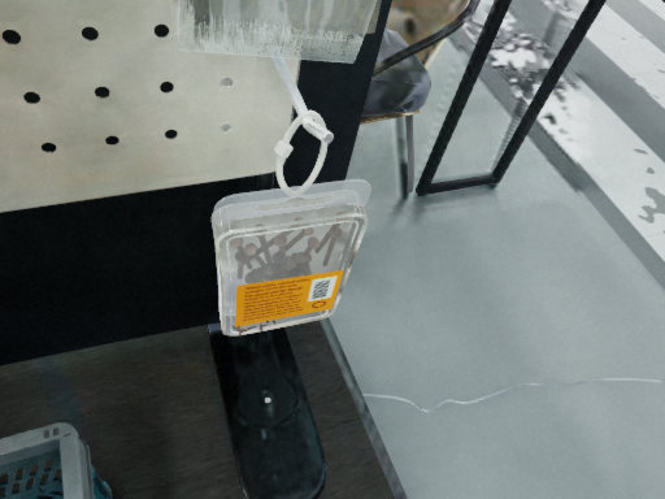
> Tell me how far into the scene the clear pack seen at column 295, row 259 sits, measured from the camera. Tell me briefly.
About 22.6 centimeters.
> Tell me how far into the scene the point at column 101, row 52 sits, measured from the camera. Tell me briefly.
About 22.5 centimeters.
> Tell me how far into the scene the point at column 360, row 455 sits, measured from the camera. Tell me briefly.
About 48.8 centimeters.
